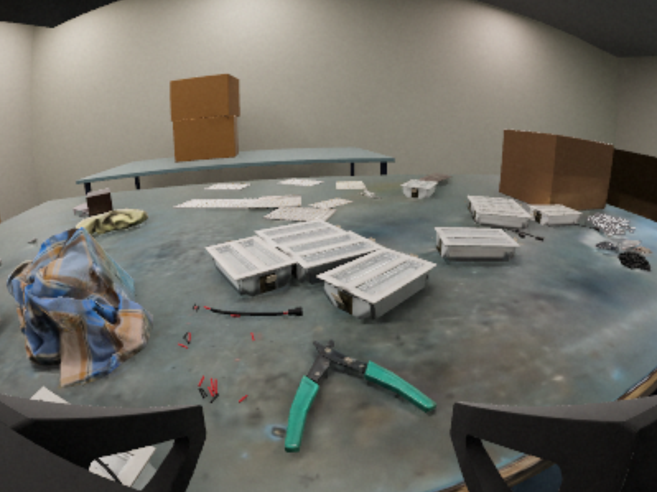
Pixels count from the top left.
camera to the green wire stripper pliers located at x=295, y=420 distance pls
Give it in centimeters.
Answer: 25.1 centimeters
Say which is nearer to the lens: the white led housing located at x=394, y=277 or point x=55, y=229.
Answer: The white led housing located at x=394, y=277
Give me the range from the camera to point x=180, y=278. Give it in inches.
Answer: 20.6 inches
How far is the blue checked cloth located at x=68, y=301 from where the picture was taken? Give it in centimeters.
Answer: 28.7 centimeters
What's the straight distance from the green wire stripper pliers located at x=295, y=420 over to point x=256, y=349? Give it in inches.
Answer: 4.9 inches
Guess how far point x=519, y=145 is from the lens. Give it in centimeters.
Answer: 101.1 centimeters
